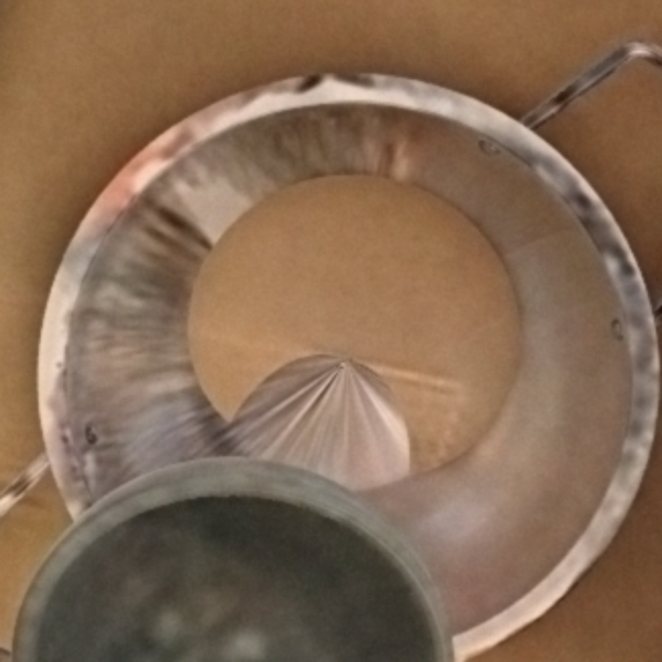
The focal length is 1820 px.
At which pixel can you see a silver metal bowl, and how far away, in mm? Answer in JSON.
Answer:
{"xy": [145, 388], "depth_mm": 313}

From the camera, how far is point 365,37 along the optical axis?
0.997 ft

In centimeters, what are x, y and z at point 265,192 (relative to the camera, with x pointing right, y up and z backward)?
(-1.1, 2.3, -31.0)

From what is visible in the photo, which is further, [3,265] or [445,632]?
[3,265]

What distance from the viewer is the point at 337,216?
0.311 meters

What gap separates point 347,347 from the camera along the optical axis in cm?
31.6

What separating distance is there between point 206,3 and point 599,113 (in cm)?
6.8

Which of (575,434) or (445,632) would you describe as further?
(575,434)

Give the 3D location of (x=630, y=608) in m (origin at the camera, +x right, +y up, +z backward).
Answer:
(0.054, -0.050, -0.325)

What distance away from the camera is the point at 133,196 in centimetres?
28.5

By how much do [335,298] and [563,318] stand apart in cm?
3.9

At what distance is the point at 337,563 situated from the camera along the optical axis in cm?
15.7

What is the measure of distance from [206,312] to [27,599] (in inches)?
6.81

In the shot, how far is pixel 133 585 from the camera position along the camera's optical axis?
0.518 ft

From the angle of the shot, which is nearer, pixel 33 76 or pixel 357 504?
pixel 357 504

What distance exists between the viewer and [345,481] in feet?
1.052

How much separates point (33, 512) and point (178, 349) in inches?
1.61

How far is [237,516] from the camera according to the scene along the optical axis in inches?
6.16
